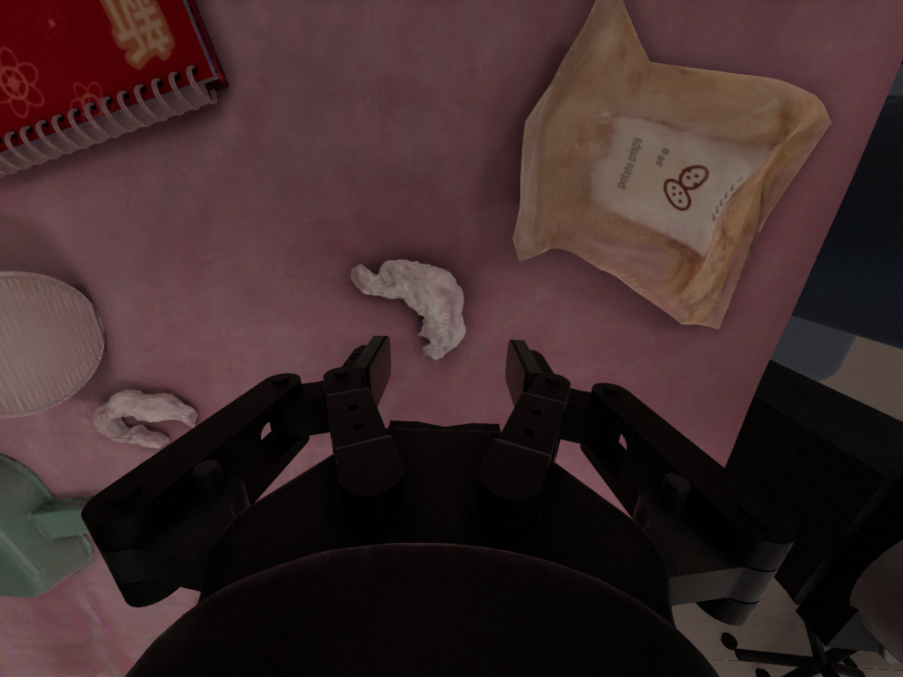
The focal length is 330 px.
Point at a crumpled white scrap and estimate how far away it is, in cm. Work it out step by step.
Location: (443, 289)
Edges: (385, 261), (462, 338)
Size in the image = sqrt((462 - 385)**2 + (338 - 261)**2) = 109 px
True size ~ 6.1 cm
Distance = focal length * true size / size in the image = 330 * 6.1 / 109 = 18.5 cm
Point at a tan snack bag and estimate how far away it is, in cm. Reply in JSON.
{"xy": [699, 170], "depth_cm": 13.8}
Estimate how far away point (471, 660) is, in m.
0.023
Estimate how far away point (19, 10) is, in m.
0.144
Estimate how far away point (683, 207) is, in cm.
13.9
